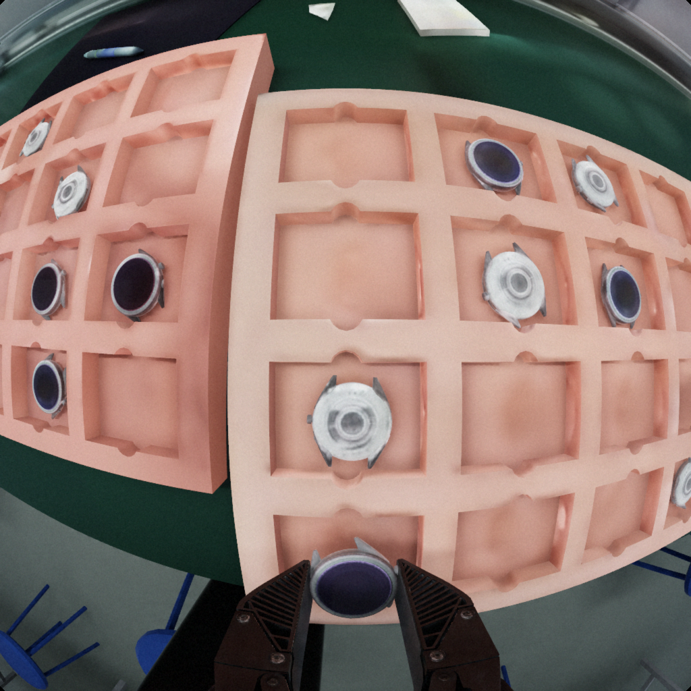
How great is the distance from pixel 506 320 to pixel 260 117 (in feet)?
0.662

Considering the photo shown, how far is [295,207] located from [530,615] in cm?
156.1

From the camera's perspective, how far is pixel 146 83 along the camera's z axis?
18.3 centimetres

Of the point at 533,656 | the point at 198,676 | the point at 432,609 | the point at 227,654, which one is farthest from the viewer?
the point at 533,656

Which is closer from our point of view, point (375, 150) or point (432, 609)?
point (432, 609)

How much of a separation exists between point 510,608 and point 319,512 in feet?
4.390

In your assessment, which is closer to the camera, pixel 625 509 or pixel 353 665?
pixel 625 509

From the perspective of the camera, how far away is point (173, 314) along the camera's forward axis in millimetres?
193

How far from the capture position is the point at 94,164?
19.6 cm

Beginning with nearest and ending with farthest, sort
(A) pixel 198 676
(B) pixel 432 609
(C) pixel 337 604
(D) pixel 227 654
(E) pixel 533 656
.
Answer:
(D) pixel 227 654
(B) pixel 432 609
(C) pixel 337 604
(A) pixel 198 676
(E) pixel 533 656

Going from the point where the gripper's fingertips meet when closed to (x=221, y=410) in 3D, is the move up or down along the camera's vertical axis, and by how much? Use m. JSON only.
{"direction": "up", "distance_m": 0.076}

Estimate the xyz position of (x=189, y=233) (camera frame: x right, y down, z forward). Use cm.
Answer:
(-9.2, -6.7, 17.6)

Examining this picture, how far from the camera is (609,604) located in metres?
0.875

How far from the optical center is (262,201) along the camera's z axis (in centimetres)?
17.2

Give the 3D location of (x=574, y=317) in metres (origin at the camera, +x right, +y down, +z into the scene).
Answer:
(0.139, -0.017, 0.170)

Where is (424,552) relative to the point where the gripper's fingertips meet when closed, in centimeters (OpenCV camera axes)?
(3.9, -0.3, 1.7)

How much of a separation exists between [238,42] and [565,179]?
270mm

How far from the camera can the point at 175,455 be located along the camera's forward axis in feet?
0.584

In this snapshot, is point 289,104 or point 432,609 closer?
point 432,609

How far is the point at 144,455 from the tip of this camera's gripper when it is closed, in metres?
0.141

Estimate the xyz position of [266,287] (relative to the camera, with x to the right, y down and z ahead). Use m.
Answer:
(-0.040, -0.030, 0.167)

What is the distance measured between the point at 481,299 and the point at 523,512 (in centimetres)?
13.7

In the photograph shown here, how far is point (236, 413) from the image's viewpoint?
0.161 metres

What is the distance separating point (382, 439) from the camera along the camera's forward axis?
0.549ft

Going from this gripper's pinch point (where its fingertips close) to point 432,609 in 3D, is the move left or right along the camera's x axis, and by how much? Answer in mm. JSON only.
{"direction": "right", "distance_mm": 29}

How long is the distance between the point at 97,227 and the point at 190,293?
9.8cm

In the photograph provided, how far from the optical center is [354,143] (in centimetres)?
19.3
